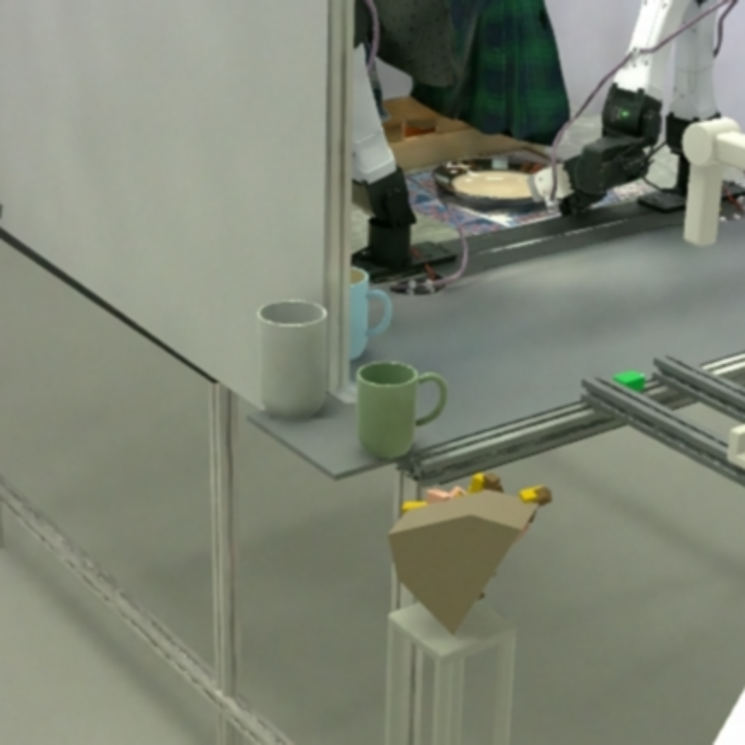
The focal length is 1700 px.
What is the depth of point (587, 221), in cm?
268.3
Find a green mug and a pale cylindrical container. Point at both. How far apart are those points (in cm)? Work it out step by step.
Green mug: pixel (385, 395), depth: about 185.7 cm
Pale cylindrical container: pixel (297, 354), depth: about 194.2 cm
Offset in the image plane: about 11.5 cm
Depth offset = 194.2 - 185.7 = 8.5 cm
Distance = sqrt(offset in the image plane^2 + depth offset^2) = sqrt(11.5^2 + 8.5^2) = 14.3 cm
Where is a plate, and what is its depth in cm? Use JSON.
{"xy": [495, 190], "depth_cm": 279.6}
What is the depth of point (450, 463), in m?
1.923
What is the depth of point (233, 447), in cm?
234.6
